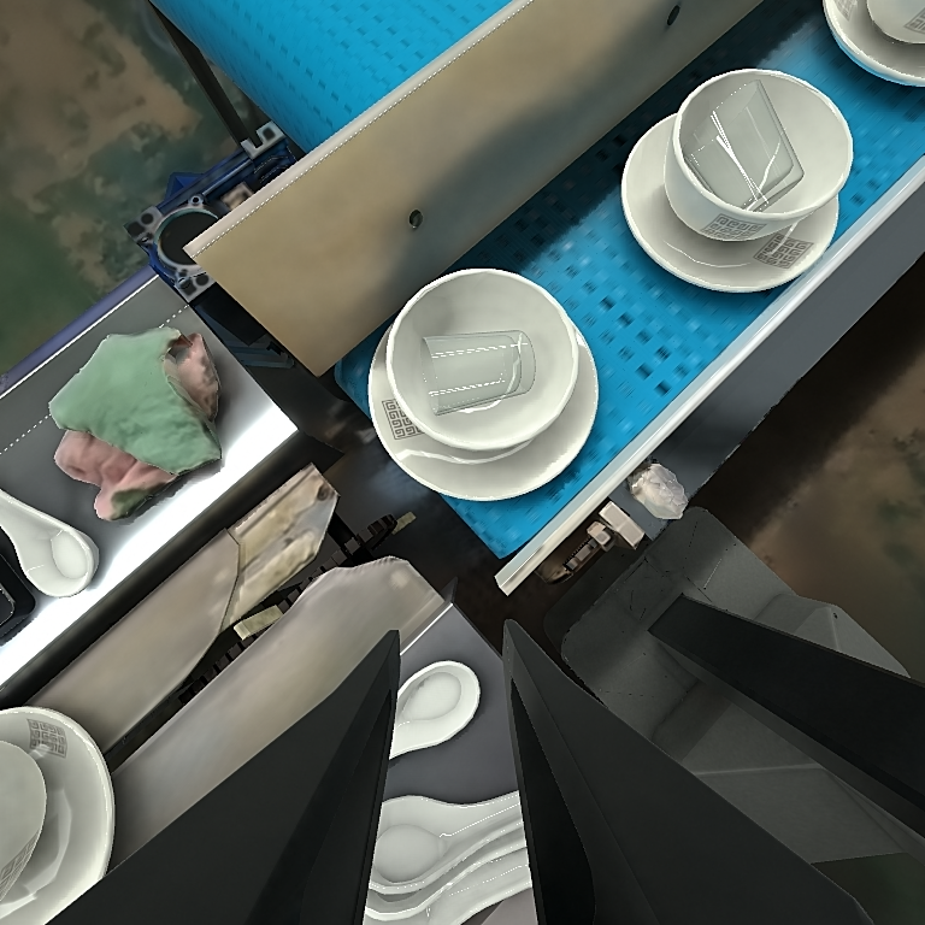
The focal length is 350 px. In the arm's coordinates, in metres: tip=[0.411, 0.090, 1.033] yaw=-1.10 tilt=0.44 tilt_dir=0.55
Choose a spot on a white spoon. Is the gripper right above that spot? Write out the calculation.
White spoon: at (423, 725)
Going straight down, the gripper lands at: (467, 528)
Error right in the image ≈ -0.025 m
Error up in the image ≈ -0.095 m
Image right, in the arm's axes = (cos(yaw), sin(yaw)) = (cos(-1.10), sin(-1.10)) = (0.454, -0.891)
Image up, in the arm's axes = (-sin(yaw), cos(yaw)) = (0.891, 0.454)
Move = error right * image right + error up * image up = -0.025 * (0.454, -0.891) + (-0.095) * (0.891, 0.454) = (-0.096, -0.021) m
Target = tip + move = (0.411, 0.090) + (-0.096, -0.021) = (0.315, 0.069) m
Length of the move = sqrt((-0.096)^2 + (-0.021)^2) = 0.098 m
Lined up (within 0.02 m)? 0.098 >= 0.02, so no
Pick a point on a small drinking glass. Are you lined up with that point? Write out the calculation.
Small drinking glass: at (498, 371)
Going straight down, the gripper lands at: (467, 528)
Error right in the image ≈ 0.022 m
Error up in the image ≈ 0.120 m
Image right, in the arm's axes = (cos(yaw), sin(yaw)) = (cos(-1.10), sin(-1.10)) = (0.454, -0.891)
Image up, in the arm's axes = (-sin(yaw), cos(yaw)) = (0.891, 0.454)
Move = error right * image right + error up * image up = 0.022 * (0.454, -0.891) + 0.120 * (0.891, 0.454) = (0.117, 0.035) m
Target = tip + move = (0.411, 0.090) + (0.117, 0.035) = (0.528, 0.125) m
Length of the move = sqrt(0.117^2 + 0.035^2) = 0.122 m
Lined up (within 0.02 m)? 0.122 >= 0.02, so no
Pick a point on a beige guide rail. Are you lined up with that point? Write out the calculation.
Beige guide rail: at (441, 131)
Going straight down, the gripper lands at: (467, 528)
Error right in the image ≈ -0.009 m
Error up in the image ≈ 0.238 m
Image right, in the arm's axes = (cos(yaw), sin(yaw)) = (cos(-1.10), sin(-1.10)) = (0.454, -0.891)
Image up, in the arm's axes = (-sin(yaw), cos(yaw)) = (0.891, 0.454)
Move = error right * image right + error up * image up = -0.009 * (0.454, -0.891) + 0.238 * (0.891, 0.454) = (0.208, 0.116) m
Target = tip + move = (0.411, 0.090) + (0.208, 0.116) = (0.619, 0.206) m
Length of the move = sqrt(0.208^2 + 0.116^2) = 0.238 m
Lined up (within 0.02 m)? 0.238 >= 0.02, so no
